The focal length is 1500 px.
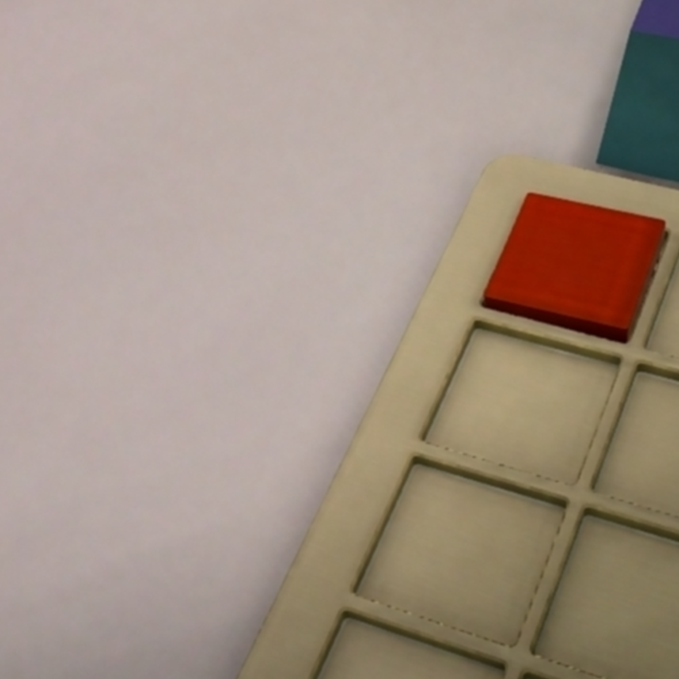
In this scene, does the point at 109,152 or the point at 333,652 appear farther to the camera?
the point at 109,152

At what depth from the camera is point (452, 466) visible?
237 mm

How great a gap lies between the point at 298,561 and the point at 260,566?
0.034ft

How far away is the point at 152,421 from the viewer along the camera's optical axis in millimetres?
257

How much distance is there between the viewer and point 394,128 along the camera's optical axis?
293 mm

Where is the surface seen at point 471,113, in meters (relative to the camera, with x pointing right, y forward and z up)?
(0.026, 0.293, 0.044)

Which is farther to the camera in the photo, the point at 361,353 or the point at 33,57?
the point at 33,57

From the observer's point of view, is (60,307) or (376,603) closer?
(376,603)

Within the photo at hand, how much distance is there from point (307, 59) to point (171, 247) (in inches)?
2.16

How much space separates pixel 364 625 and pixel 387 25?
13.9 centimetres

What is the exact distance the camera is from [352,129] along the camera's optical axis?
0.294m

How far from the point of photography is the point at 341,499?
0.235 metres

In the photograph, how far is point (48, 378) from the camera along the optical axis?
0.872ft

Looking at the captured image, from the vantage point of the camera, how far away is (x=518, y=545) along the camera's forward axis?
23.0 cm

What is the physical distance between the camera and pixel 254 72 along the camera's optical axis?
1.009 ft

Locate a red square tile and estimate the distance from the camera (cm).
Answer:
(561, 255), 25.6 cm

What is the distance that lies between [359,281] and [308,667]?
0.078 metres

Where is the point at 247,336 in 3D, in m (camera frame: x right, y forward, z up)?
(-0.016, 0.266, 0.001)
